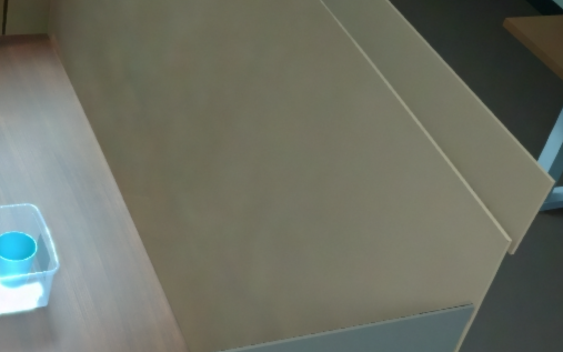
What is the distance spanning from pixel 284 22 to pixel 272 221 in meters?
0.285

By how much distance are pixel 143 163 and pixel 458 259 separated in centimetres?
100.4

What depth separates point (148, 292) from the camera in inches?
74.29

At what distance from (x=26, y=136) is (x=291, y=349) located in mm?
1369

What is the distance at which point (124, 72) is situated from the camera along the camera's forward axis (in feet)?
6.567

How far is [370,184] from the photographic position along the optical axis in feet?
3.931

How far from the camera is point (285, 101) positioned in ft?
4.539

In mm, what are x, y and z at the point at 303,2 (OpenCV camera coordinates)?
(29, -226, 1315)

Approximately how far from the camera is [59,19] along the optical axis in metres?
2.390

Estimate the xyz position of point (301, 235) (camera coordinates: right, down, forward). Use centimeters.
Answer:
(2.7, 8.0, 137.1)

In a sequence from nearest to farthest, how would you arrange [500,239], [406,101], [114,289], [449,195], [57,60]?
[500,239], [449,195], [406,101], [114,289], [57,60]

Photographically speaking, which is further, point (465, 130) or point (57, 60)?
point (57, 60)

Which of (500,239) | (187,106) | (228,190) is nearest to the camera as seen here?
(500,239)

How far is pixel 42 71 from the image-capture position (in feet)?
7.754

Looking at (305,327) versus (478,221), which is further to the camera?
(305,327)

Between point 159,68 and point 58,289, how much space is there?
0.443 meters

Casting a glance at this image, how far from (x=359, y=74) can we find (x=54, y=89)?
50.33 inches

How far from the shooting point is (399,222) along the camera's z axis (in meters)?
1.147

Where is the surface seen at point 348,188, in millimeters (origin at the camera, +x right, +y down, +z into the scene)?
(81, 15, 1247)

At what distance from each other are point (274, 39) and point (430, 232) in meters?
0.430

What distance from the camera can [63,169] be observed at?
2105mm

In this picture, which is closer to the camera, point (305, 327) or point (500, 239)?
point (500, 239)

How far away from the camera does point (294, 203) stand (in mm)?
1382
